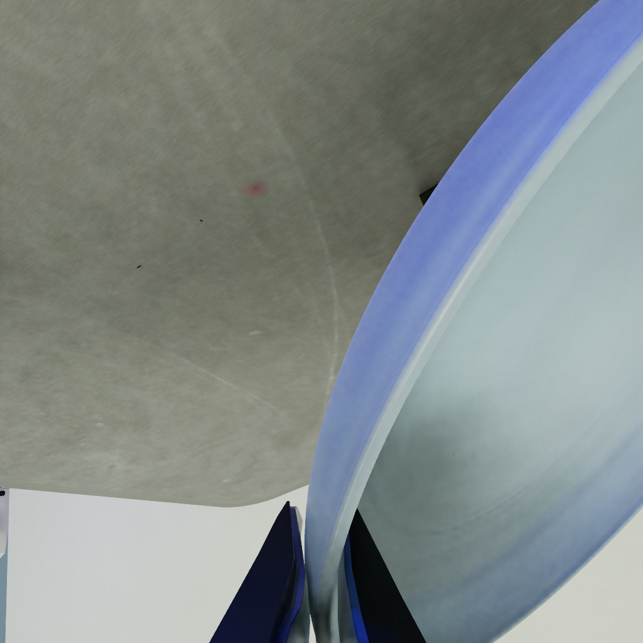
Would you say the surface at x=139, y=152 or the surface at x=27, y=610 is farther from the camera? the surface at x=27, y=610
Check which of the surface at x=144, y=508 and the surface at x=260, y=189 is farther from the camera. the surface at x=144, y=508
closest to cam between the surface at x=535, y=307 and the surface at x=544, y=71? the surface at x=544, y=71
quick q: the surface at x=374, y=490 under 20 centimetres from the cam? yes
